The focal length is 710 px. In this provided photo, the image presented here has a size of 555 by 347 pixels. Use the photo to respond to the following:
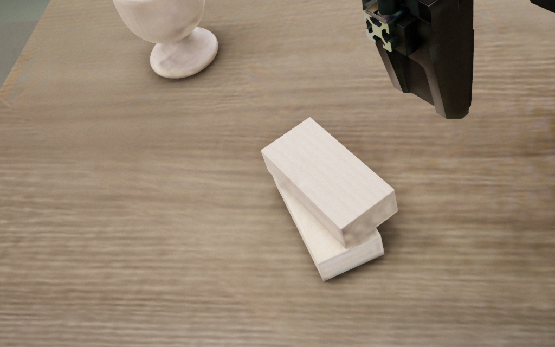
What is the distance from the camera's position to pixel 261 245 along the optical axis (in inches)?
12.74

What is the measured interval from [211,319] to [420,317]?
0.09m

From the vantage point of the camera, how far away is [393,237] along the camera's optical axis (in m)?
0.31

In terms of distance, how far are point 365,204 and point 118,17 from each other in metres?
0.25

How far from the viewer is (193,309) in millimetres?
310

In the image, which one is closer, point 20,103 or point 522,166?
point 522,166

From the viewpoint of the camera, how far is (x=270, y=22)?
42.5cm

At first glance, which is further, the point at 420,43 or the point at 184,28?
the point at 184,28

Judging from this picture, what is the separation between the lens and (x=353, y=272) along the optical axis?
30.3cm

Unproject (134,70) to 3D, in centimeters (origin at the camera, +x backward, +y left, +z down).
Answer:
(-42.6, 8.6, -6.2)

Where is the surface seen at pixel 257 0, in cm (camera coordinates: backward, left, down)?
(-44.2, 1.2, -10.8)

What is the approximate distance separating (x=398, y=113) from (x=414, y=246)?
0.08 metres

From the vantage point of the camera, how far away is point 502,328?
0.896 feet

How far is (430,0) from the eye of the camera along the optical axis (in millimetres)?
188

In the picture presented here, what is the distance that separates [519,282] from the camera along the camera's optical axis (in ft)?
0.93

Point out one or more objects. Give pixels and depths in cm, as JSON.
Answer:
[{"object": "flat wooden block", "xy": [316, 156], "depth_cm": 30.9}]

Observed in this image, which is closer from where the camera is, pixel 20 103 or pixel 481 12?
pixel 481 12

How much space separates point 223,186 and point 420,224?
0.327 feet
